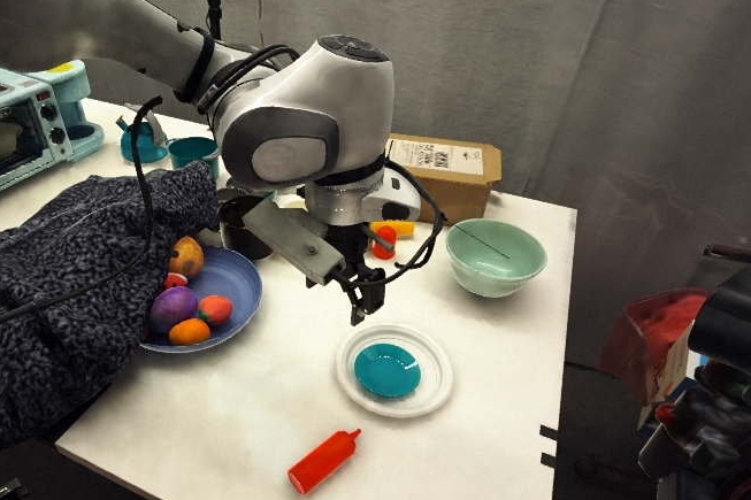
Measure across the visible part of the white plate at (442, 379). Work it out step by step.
Physical size ≈ 17.6 cm
Opposite edges: (334, 369), (453, 369)
Size in the image = 453 - 334 = 119 px
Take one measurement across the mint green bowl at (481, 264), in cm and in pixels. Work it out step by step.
Physical size ≈ 16.3 cm
Opposite edges: (450, 265), (542, 245)
Size in the image = √((542 - 450)² + (265 - 245)²) = 94 px
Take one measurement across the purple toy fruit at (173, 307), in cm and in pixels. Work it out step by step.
Physical size ≈ 8.2 cm
Opposite edges: (148, 322), (195, 295)
Size in the image = √((195 - 148)² + (322 - 295)²) = 54 px
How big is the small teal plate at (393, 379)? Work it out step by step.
Physical size ≈ 10.0 cm
Opposite edges: (354, 370), (420, 370)
Size in the image = 420 - 354 = 66 px
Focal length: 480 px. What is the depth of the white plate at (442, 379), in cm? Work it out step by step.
Depth = focal length · physical size / size in the image = 480 · 17.6 / 119 = 71.0 cm
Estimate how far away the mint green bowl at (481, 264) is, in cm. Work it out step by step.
Depth = focal length · physical size / size in the image = 480 · 16.3 / 94 = 83.2 cm
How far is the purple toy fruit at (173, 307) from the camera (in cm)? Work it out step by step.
Depth = focal length · physical size / size in the image = 480 · 8.2 / 54 = 72.9 cm
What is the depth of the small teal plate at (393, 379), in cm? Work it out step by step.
Depth = focal length · physical size / size in the image = 480 · 10.0 / 66 = 72.7 cm
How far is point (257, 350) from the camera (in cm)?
75.0
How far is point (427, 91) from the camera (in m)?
1.262
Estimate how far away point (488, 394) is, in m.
0.694
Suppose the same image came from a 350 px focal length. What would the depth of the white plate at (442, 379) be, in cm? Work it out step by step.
Depth = focal length · physical size / size in the image = 350 · 17.6 / 119 = 51.8 cm
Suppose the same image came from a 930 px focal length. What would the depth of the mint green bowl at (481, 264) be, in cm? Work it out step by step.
Depth = focal length · physical size / size in the image = 930 · 16.3 / 94 = 161.3 cm
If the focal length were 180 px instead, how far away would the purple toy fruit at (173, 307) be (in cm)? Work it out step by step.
Depth = focal length · physical size / size in the image = 180 · 8.2 / 54 = 27.3 cm
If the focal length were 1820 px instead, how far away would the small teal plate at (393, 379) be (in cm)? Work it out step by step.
Depth = focal length · physical size / size in the image = 1820 · 10.0 / 66 = 275.8 cm
